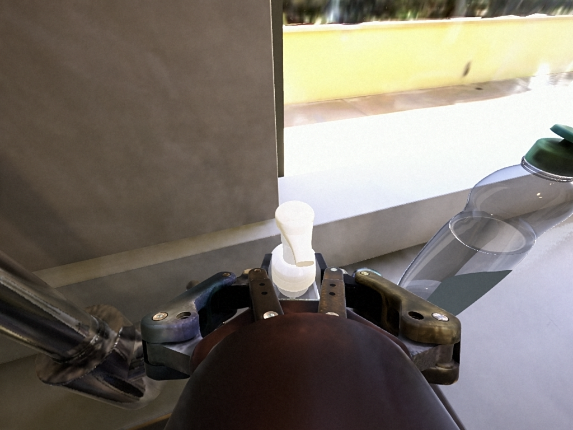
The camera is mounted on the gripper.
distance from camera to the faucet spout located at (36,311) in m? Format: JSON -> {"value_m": 0.122}
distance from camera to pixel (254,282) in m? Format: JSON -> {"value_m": 0.122}
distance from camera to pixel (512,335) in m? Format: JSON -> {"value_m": 0.268}
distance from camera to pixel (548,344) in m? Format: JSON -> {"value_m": 0.261}
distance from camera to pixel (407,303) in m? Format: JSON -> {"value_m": 0.109}
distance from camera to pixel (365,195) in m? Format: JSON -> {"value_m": 0.290}
